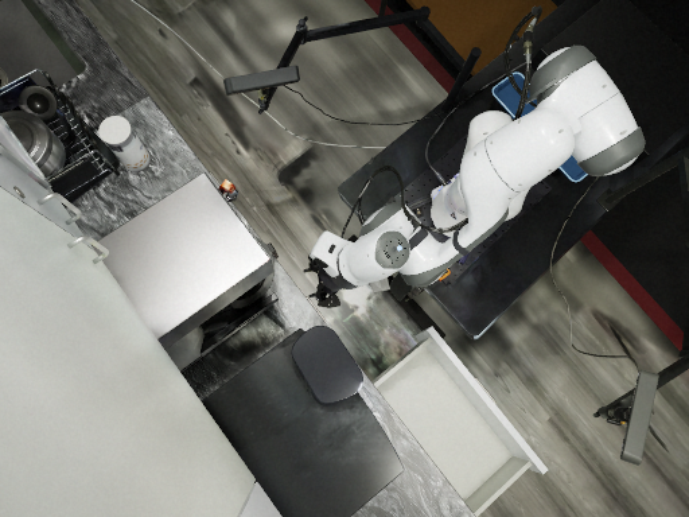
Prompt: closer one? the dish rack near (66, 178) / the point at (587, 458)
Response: the dish rack near (66, 178)

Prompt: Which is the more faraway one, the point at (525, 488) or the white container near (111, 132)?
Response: the point at (525, 488)

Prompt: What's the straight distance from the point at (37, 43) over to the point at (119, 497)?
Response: 178 centimeters

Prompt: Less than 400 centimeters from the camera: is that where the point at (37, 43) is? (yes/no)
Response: yes

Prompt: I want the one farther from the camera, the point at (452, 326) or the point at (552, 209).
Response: the point at (452, 326)

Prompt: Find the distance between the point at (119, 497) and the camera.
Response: 37 centimeters

